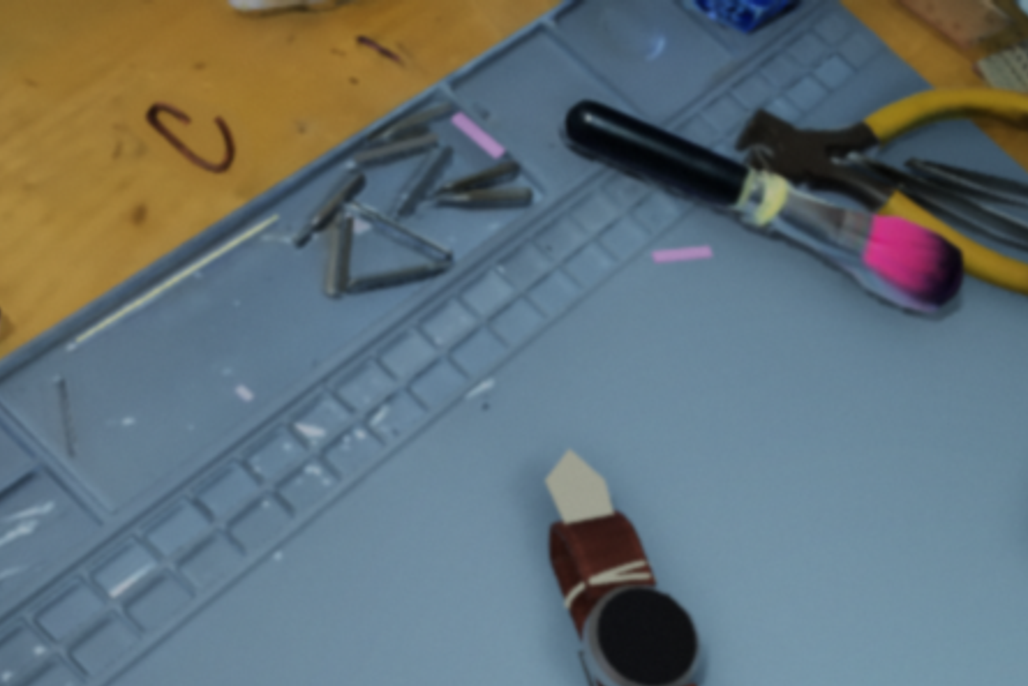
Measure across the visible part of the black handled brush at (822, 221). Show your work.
Real size: about 11.9 cm
Endpoints: (578, 100), (958, 288)
Size in the image = sqrt((958 - 578)^2 + (288 - 100)^2) = 424 px
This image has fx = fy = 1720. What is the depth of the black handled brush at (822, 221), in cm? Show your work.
Depth = focal length * real size / size in the image = 1720 * 11.9 / 424 = 48.3 cm
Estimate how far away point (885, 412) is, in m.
0.478
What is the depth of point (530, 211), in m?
0.468
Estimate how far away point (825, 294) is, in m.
0.491
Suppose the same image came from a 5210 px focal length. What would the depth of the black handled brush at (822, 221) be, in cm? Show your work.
Depth = focal length * real size / size in the image = 5210 * 11.9 / 424 = 146.2 cm
